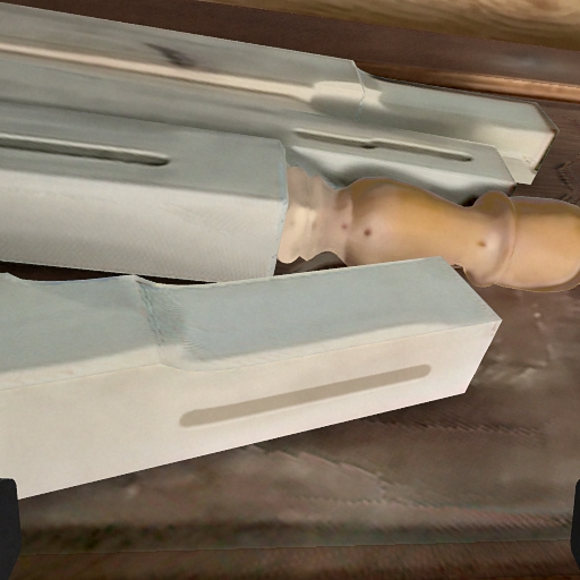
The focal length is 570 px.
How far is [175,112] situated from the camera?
370 millimetres

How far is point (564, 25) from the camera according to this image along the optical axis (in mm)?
1298

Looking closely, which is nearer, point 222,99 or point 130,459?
point 130,459

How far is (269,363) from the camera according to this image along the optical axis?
235 millimetres

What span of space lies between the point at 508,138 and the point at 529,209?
0.15 meters

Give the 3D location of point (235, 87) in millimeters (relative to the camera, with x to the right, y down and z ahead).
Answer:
(-42, -156, 437)

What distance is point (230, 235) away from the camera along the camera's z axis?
0.33m

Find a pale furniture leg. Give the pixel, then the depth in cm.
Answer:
(327,357), 24.7 cm

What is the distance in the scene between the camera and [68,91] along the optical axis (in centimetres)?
36.5

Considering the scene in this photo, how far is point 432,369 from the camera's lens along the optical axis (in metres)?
0.29

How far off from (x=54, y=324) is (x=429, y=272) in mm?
189

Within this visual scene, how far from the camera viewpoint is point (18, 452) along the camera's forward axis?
0.21 meters

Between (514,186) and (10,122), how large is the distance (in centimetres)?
31.8

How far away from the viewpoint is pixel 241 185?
313 millimetres

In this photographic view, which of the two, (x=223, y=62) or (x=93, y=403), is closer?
(x=93, y=403)

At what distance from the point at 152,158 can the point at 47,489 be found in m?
0.18

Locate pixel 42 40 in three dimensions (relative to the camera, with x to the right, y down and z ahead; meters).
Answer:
(-0.179, -0.181, 0.410)

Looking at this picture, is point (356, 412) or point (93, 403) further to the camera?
point (356, 412)
